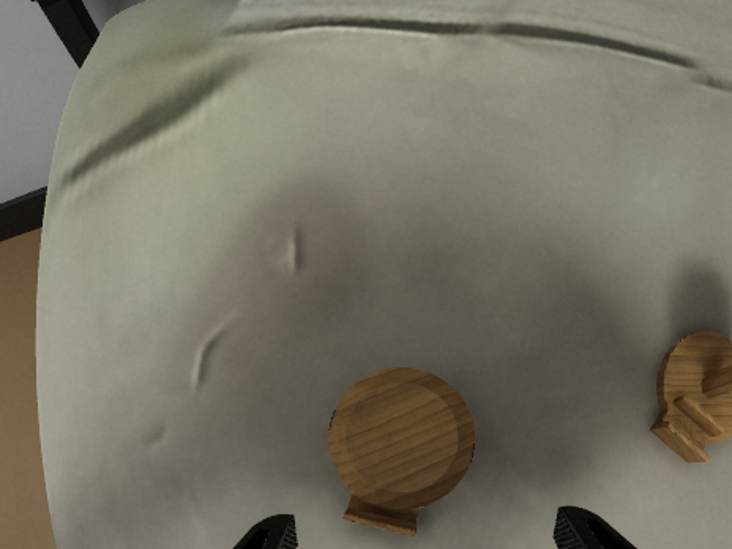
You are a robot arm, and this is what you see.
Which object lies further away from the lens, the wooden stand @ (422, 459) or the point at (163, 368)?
The point at (163, 368) lies farther out.
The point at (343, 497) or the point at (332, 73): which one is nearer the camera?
The point at (343, 497), I think.
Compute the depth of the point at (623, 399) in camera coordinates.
I'd estimate 17.8 cm.
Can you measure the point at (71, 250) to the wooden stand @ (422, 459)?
Looks like 21.0 cm.
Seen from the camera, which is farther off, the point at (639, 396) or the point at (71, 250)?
The point at (71, 250), by depth.
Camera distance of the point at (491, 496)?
Somewhere near 16.9 cm.
